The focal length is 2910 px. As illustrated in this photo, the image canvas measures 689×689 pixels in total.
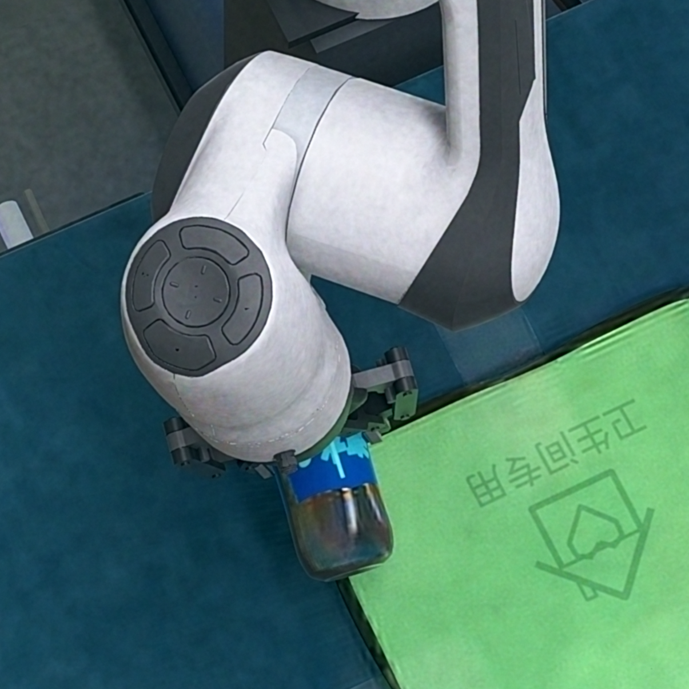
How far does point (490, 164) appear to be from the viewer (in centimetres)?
131.0

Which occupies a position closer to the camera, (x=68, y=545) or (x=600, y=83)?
(x=68, y=545)

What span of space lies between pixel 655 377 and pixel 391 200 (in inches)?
17.72

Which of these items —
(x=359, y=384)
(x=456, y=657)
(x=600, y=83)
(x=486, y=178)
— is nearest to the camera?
(x=486, y=178)

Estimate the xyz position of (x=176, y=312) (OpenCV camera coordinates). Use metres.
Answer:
(-0.075, -0.014, 1.307)

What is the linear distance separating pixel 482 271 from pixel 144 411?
0.442 meters

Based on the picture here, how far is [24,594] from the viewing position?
1688mm

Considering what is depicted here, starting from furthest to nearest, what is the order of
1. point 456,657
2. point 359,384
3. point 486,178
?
1. point 456,657
2. point 359,384
3. point 486,178

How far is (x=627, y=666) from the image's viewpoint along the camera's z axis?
1684 millimetres

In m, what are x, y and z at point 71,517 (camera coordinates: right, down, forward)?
(-0.160, 0.101, 1.705)

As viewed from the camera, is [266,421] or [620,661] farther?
[620,661]

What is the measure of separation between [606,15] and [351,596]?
411 millimetres

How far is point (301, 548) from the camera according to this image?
1602mm

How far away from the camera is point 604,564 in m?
1.704

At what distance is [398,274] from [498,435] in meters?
0.397

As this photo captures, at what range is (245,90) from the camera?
136.0 cm

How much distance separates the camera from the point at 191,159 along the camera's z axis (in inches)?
53.59

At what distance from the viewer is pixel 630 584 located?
1700 millimetres

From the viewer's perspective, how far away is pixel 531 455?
1.725 m

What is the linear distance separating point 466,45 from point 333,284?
1.628 ft

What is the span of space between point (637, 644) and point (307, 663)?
191 mm

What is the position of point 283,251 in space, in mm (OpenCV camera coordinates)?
(-28, -42, 1336)

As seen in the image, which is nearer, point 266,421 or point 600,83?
point 266,421
